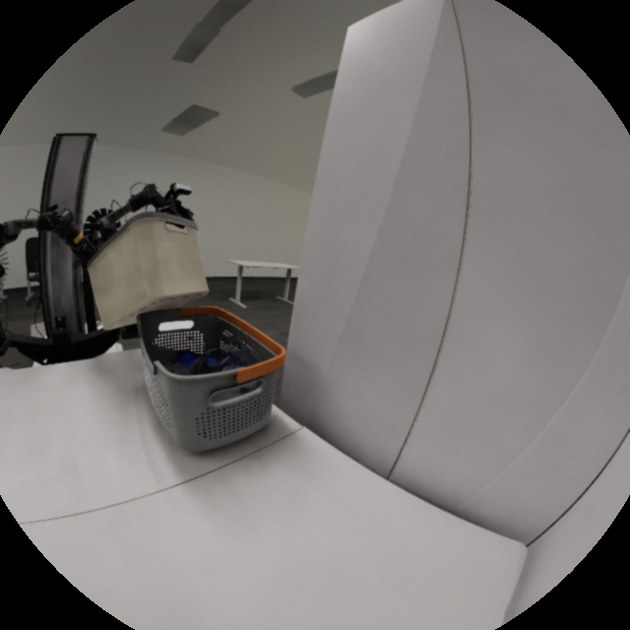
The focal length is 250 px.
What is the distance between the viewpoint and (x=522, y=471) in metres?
0.27

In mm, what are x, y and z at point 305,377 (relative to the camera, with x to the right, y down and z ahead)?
(-23, 154, 604)

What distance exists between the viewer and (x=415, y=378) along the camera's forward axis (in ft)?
1.30

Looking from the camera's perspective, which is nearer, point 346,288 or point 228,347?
point 346,288

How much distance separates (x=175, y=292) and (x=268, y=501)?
484 millimetres

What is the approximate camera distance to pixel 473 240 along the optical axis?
30.8 cm

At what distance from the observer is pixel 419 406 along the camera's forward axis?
0.39 m

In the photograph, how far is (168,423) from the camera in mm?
400

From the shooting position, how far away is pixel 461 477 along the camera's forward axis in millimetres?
347

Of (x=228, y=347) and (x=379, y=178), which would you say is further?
(x=228, y=347)

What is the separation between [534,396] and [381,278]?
1.100 feet

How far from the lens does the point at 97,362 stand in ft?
1.89

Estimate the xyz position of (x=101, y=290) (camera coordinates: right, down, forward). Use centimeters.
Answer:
(-59.2, -6.7, 51.5)

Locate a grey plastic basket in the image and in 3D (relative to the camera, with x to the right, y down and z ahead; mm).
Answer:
(182, 397), at (-214, 133, 351)

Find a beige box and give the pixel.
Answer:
[170,258]

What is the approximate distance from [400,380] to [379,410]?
83 millimetres

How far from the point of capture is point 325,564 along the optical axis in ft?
0.77

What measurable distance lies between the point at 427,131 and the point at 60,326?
122.7 cm

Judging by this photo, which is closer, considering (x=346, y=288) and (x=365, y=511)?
(x=365, y=511)
